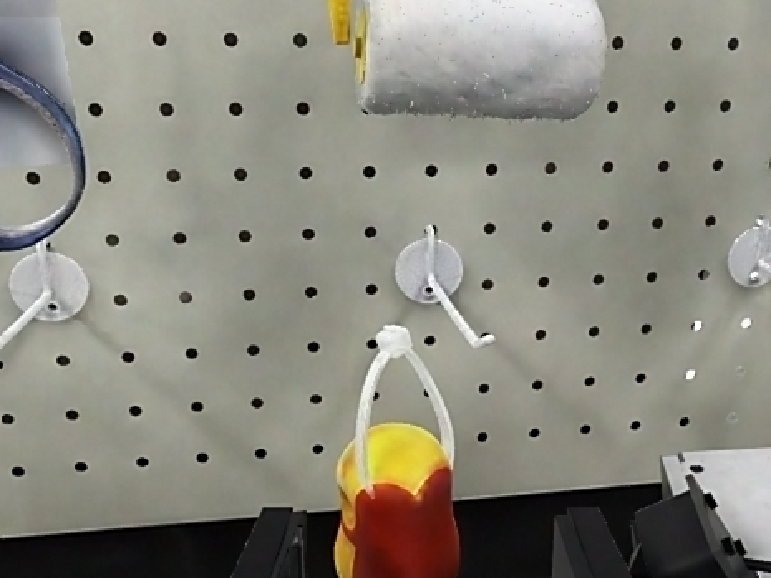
### Please give the three-axis offset from the jaws to the paint roller at x=481, y=55.
right: 1.7 cm, up: 11.3 cm, forward: 8.9 cm

### how to center the jaws on the point at x=7, y=171? left or right, up or down, how much
left: 18.0 cm, up: 7.1 cm

### distance gripper fingertips→the point at x=319, y=360?
19.4 cm

### How distant is the point at x=413, y=419 from the gripper fingertips?
20.5 cm

### How far in front of the end effector tip, along its axis, is the point at x=7, y=171?
15.8 cm

